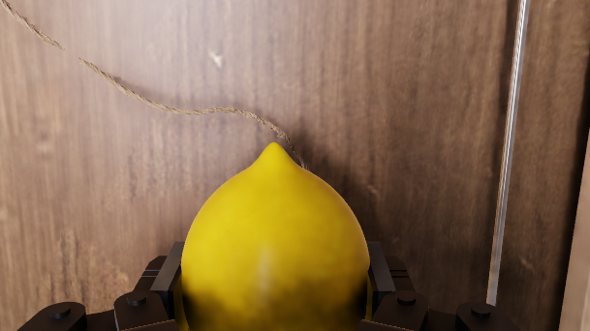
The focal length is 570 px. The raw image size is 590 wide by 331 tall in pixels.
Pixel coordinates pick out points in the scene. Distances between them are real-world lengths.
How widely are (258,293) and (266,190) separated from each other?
29 mm

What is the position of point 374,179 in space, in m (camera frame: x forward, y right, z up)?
(0.214, 0.030, -0.005)

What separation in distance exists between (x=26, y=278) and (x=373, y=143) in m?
0.145

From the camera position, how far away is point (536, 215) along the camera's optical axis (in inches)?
8.59

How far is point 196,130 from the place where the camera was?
20.8cm

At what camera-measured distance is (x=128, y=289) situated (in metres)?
0.227

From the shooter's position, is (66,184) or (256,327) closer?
(256,327)

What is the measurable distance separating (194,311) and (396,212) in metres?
0.090

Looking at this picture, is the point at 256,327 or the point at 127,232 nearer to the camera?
the point at 256,327

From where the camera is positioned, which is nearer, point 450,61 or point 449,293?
point 450,61

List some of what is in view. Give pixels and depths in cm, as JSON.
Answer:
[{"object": "thin twisted string", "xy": [139, 98], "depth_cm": 19.5}]

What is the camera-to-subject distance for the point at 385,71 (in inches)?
7.96

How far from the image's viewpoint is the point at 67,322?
14.1 centimetres

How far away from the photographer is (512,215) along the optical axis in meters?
0.218

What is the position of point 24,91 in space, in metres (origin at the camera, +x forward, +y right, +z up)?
(0.204, -0.096, 0.026)

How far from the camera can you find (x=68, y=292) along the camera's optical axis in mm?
228

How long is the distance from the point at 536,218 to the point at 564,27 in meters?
0.071

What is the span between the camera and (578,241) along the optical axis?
0.199m
